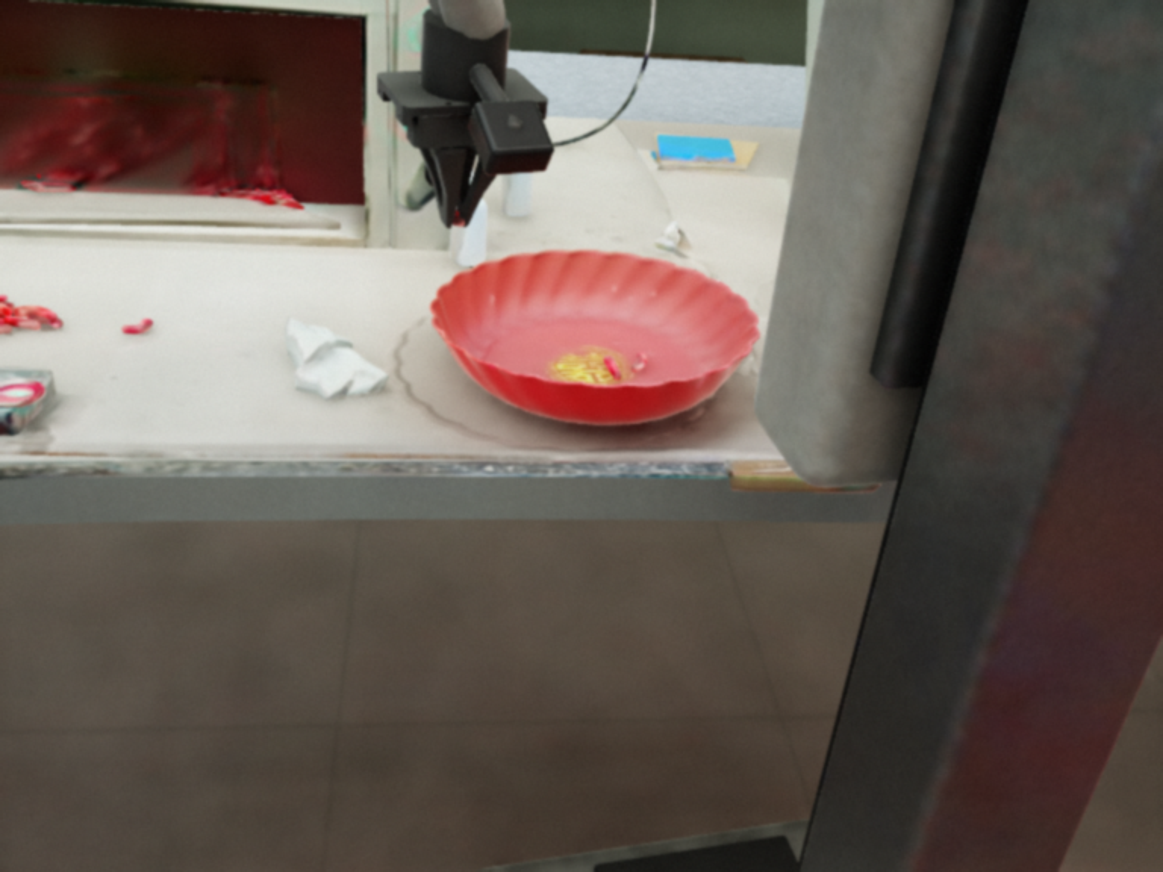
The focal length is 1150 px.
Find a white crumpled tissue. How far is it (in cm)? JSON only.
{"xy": [327, 370], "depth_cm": 84.0}
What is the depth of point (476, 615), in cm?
171.7
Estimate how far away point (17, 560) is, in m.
1.743
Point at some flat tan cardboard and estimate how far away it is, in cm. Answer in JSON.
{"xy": [745, 150], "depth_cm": 141.8}
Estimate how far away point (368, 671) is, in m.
1.599
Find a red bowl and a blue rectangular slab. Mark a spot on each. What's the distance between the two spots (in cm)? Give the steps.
Red bowl: at (579, 309), depth ≈ 97.9 cm
Blue rectangular slab: at (712, 152), depth ≈ 137.8 cm
Difference in the image plane ≈ 28.1 cm
Depth difference = 137.8 - 97.9 = 39.9 cm
Distance = sqrt(difference in the image plane^2 + depth difference^2) = sqrt(28.1^2 + 39.9^2) = 48.8 cm
